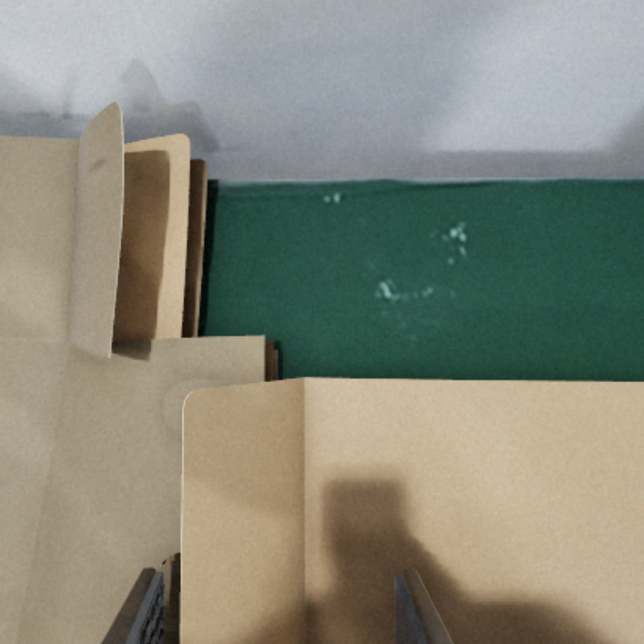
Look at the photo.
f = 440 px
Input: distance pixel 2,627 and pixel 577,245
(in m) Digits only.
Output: 0.278
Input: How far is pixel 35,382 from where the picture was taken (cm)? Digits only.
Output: 18.1
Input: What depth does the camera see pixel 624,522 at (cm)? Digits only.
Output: 18.3
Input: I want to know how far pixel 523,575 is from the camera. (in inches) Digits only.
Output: 7.1
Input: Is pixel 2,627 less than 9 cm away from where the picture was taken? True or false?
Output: false
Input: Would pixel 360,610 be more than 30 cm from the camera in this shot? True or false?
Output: false
